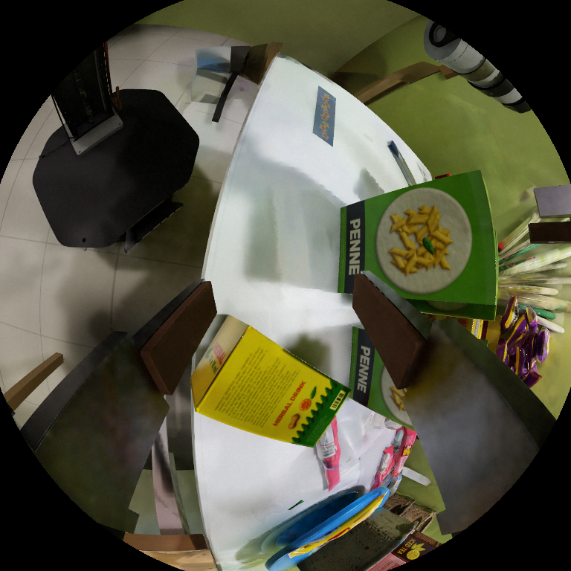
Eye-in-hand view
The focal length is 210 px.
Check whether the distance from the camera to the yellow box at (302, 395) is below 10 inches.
Yes

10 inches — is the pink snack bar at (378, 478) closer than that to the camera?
No

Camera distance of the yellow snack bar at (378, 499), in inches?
Around 8 inches.

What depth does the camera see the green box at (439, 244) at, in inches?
I'd estimate 5 inches.

